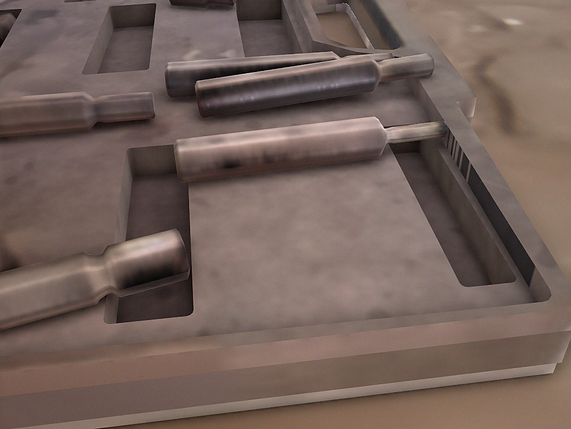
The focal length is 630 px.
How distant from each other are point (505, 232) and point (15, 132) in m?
0.138

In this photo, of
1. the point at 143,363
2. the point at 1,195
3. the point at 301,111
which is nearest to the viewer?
the point at 143,363

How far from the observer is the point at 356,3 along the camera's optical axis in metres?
0.279

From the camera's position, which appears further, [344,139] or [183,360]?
[344,139]

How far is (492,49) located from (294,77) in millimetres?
115

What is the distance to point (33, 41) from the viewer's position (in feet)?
0.798

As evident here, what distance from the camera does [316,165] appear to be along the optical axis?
169mm

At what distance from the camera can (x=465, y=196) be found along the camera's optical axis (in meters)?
0.157

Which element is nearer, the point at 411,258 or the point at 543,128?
the point at 411,258

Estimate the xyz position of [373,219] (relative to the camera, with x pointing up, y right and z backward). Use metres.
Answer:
(-0.001, 0.021, -0.150)

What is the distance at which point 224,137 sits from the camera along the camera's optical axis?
0.534 ft

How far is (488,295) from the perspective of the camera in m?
0.129

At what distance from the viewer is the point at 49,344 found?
122 millimetres

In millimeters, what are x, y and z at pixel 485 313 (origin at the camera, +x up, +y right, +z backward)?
(-19, 38, -117)

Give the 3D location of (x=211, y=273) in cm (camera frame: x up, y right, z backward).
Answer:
(-1.3, -1.6, -13.7)

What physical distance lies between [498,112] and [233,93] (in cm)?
9.6

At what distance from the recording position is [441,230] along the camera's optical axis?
16.2cm

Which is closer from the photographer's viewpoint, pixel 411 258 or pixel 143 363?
pixel 143 363

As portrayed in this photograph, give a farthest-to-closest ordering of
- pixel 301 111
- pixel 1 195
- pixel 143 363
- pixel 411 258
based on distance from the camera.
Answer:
1. pixel 301 111
2. pixel 1 195
3. pixel 411 258
4. pixel 143 363

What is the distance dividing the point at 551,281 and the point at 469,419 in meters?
0.032

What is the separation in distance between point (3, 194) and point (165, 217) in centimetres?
4.2

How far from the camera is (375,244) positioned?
143mm
